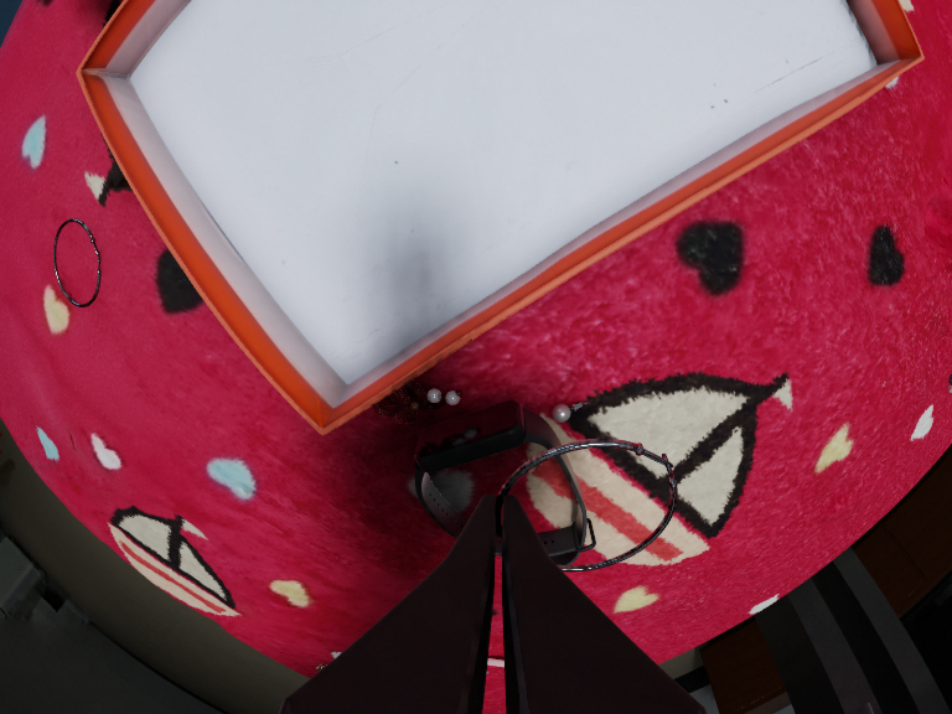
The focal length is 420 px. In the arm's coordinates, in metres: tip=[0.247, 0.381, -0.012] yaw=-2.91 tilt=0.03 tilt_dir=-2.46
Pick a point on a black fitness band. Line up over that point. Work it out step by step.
Black fitness band: pixel (435, 446)
Spot straight below the gripper: (496, 388)
Offset right in the image ≈ -0.024 m
Offset up in the image ≈ -0.015 m
Image right, in the arm's axes = (cos(yaw), sin(yaw)) = (cos(-2.91), sin(-2.91)) = (-0.973, -0.230)
Image up, in the arm's axes = (-sin(yaw), cos(yaw)) = (0.230, -0.973)
Move = offset right × image right + offset up × image up = -0.024 × (-0.973, -0.230) + (-0.015) × (0.230, -0.973) = (0.020, 0.020) m
Target = tip + move = (0.247, 0.381) + (0.020, 0.020) = (0.267, 0.401) m
Distance to move = √(0.020² + 0.020²) = 0.028 m
Lined up before the move (within 0.02 m)? 0.028 ≥ 0.02, so no
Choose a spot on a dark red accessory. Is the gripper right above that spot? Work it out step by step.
Dark red accessory: pixel (415, 404)
Spot straight below the gripper: (496, 388)
Offset right in the image ≈ -0.032 m
Offset up in the image ≈ -0.003 m
Image right, in the arm's axes = (cos(yaw), sin(yaw)) = (cos(-2.91), sin(-2.91)) = (-0.973, -0.230)
Image up, in the arm's axes = (-sin(yaw), cos(yaw)) = (0.230, -0.973)
Move = offset right × image right + offset up × image up = -0.032 × (-0.973, -0.230) + (-0.003) × (0.230, -0.973) = (0.030, 0.010) m
Target = tip + move = (0.247, 0.381) + (0.030, 0.010) = (0.277, 0.391) m
Distance to move = √(0.030² + 0.010²) = 0.032 m
Lined up (within 0.02 m)? 0.032 ≥ 0.02, so no
